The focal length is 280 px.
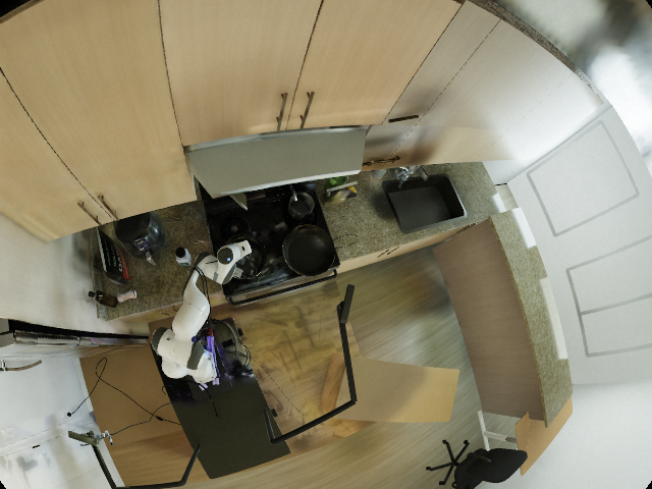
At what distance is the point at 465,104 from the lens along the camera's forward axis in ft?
3.307

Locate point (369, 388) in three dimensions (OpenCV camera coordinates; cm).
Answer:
(35.3, 117.4, 203.4)

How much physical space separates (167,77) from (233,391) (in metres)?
1.659

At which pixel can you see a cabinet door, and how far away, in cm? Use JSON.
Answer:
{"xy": [357, 49], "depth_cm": 62.4}

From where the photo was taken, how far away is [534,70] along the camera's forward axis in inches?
32.04

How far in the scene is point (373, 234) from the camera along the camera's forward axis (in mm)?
1972

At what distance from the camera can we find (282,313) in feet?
8.137

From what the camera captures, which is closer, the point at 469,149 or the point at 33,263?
the point at 33,263

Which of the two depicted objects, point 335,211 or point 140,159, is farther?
point 335,211

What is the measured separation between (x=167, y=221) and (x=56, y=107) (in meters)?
1.276

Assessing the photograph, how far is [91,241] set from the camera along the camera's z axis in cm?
130.6

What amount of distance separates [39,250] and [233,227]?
115.3 cm

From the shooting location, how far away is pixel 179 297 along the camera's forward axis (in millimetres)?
1477

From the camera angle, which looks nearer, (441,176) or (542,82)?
(542,82)

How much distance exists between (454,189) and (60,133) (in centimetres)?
273.0

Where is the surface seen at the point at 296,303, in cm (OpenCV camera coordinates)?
(-27.2, 54.8, 254.8)

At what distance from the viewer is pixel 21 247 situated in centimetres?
62.8

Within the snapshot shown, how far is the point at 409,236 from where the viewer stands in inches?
80.90
